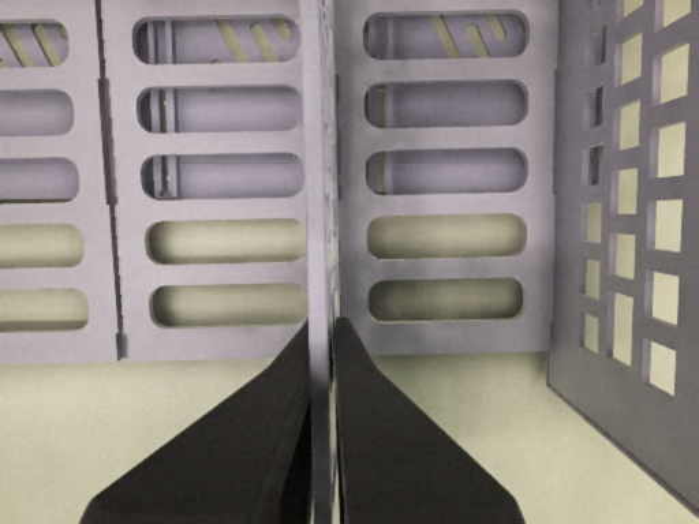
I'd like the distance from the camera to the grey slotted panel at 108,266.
About 0.177 m

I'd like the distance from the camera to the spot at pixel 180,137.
About 0.172 m

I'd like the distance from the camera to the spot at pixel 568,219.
About 0.165 m

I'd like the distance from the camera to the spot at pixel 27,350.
About 0.179 m

